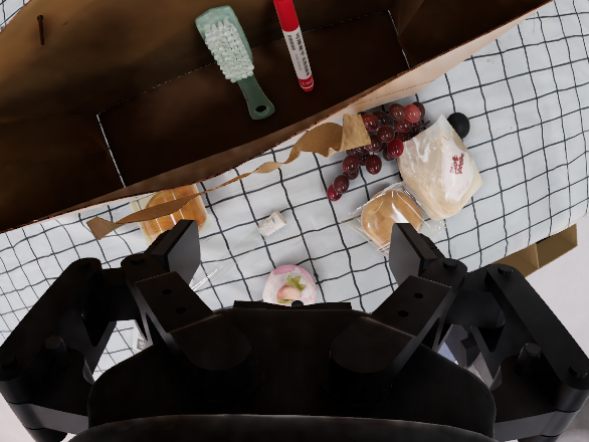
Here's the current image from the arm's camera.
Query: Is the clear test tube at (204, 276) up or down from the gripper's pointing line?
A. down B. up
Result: A
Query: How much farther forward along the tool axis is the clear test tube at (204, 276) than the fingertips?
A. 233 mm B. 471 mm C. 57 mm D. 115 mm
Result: A
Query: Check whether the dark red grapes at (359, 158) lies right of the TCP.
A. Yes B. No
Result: A
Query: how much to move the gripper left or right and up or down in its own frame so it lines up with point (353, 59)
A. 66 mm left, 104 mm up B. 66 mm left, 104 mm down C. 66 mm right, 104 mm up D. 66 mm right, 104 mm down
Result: C
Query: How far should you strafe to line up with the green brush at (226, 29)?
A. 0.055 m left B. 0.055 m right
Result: A
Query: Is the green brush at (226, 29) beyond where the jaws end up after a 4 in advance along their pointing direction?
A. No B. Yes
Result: B
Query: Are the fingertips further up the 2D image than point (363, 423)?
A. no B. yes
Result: B
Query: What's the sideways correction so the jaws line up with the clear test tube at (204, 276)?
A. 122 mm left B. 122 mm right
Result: A
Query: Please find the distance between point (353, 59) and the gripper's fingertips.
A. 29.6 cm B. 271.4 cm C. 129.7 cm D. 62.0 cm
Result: A
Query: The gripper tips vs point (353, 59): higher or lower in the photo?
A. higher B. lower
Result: B
